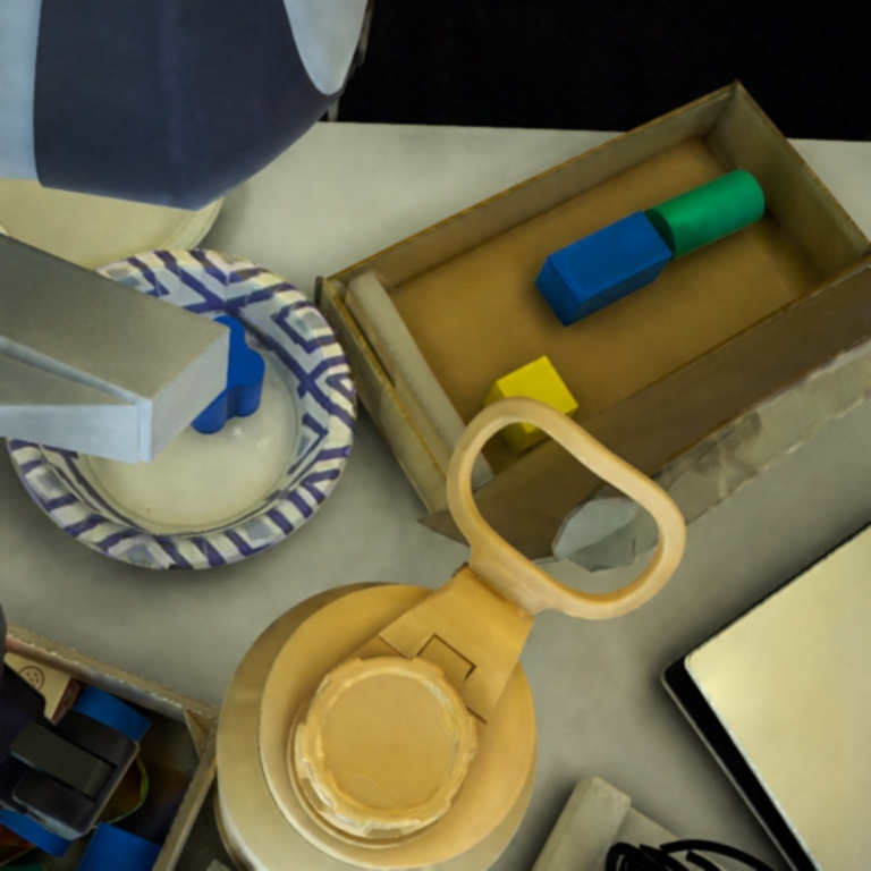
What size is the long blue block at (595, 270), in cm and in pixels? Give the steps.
Real span ≈ 6.5 cm
Endpoints: (544, 298), (660, 237)
Span in pixels = √((660 - 544)² + (298 - 237)²) = 131 px
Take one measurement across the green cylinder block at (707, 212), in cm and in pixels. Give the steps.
Real span ≈ 2.9 cm
Endpoints: (696, 188), (719, 237)
Span in pixels = √((719 - 696)² + (237 - 188)²) = 54 px
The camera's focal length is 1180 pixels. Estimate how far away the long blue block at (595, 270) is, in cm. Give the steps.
Depth = focal length · real span / span in pixels = 1180 · 6.5 / 131 = 58.5 cm
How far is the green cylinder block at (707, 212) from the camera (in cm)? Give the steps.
Depth = focal length · real span / span in pixels = 1180 · 2.9 / 54 = 63.4 cm
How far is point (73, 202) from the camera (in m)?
0.58
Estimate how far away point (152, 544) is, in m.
0.49
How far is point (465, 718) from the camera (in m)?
0.27
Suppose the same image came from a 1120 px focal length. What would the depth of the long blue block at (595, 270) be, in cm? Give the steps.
Depth = focal length · real span / span in pixels = 1120 · 6.5 / 131 = 55.6 cm
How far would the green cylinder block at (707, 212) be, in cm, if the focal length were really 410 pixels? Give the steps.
Depth = focal length · real span / span in pixels = 410 · 2.9 / 54 = 22.0 cm
